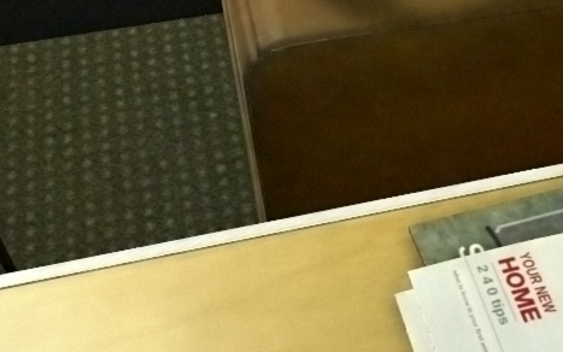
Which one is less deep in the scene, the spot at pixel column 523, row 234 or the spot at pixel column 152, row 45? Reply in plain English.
That would be the spot at pixel column 523, row 234.
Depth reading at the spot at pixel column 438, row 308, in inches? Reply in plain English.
The camera is 19.4 in from the spot at pixel column 438, row 308.
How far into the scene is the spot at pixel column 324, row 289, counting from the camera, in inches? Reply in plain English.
It's 20.2 in away.
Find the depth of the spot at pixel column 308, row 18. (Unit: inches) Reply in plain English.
Roughly 25.4 in.
